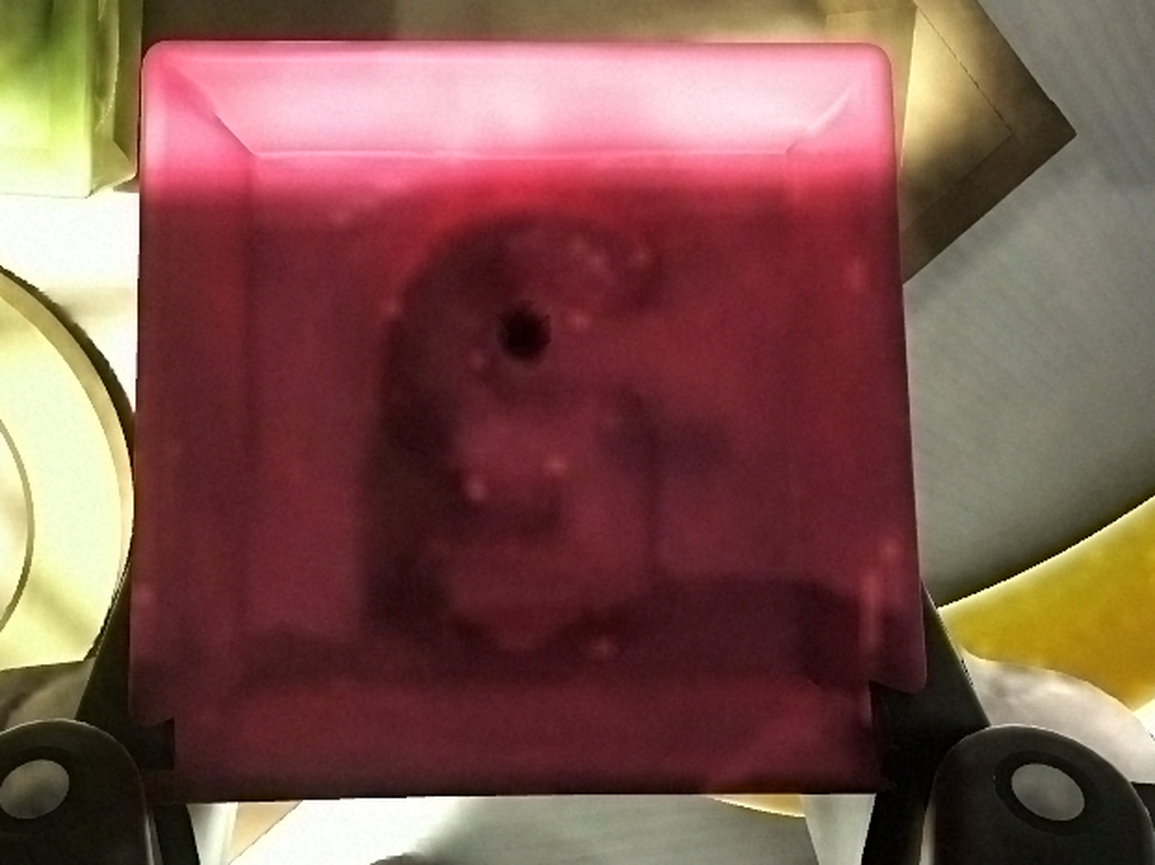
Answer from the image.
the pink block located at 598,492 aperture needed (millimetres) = 52
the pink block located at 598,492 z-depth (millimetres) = 97
